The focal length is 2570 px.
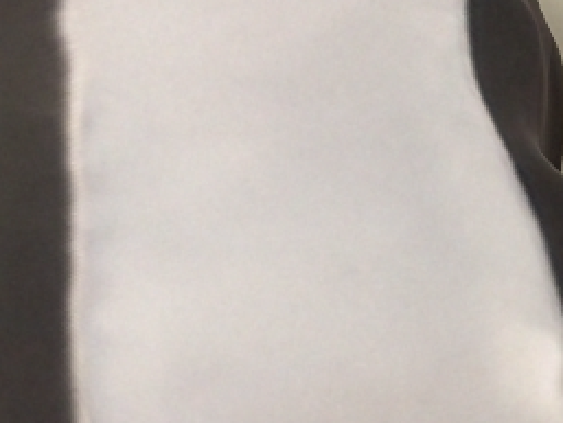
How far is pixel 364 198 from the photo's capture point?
0.354 meters

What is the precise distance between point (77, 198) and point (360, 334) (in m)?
0.053

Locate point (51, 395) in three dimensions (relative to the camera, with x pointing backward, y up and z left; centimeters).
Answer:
(-33.3, -2.4, 3.0)

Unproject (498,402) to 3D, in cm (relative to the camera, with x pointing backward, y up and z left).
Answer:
(-33.0, -2.5, -2.8)

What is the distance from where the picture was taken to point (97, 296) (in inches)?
13.62

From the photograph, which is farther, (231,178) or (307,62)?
(307,62)

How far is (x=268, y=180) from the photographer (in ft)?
1.178

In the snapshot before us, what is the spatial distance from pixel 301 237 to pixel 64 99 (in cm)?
6.0

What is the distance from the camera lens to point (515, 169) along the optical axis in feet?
1.184

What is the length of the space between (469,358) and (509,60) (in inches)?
2.85

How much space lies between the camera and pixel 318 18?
15.64 inches

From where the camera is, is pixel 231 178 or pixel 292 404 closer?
pixel 292 404

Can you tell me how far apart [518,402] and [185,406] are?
0.043 meters

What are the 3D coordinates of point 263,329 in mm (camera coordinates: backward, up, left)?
(-336, -15, 2)

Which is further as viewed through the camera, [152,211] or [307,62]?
[307,62]

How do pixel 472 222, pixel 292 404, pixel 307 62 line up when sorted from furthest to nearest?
pixel 307 62 > pixel 472 222 > pixel 292 404

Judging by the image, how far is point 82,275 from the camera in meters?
0.350

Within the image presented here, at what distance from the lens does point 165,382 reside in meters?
0.332

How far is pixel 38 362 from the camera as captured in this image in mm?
337

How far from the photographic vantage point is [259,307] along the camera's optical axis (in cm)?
33.9

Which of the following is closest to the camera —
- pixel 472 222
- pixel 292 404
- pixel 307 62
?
pixel 292 404
